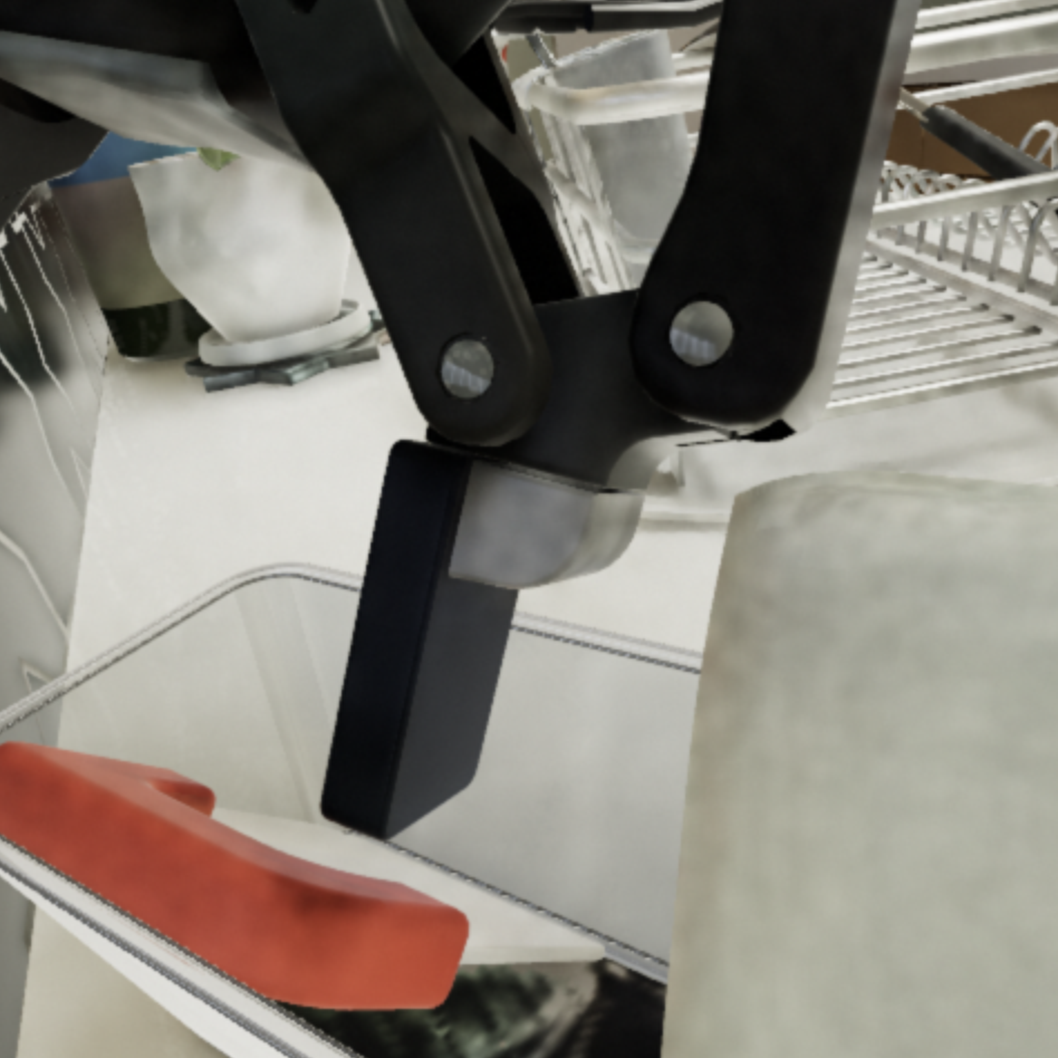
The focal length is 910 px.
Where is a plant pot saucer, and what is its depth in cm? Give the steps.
Location: (222, 353)
Edge pixels: (201, 354), (370, 316)
Apparent size = sqrt((370 - 201)**2 + (354 - 316)**2) = 173 px
Actual size ~ 10.5 cm
Depth = focal length * actual size / apparent size = 910 * 10.5 / 173 = 55.2 cm
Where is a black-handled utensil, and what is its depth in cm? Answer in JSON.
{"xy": [943, 126], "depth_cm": 42.7}
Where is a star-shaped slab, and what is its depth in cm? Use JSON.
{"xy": [297, 367], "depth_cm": 52.8}
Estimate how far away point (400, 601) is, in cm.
8.1
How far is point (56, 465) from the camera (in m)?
0.38
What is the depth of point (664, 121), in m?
0.34
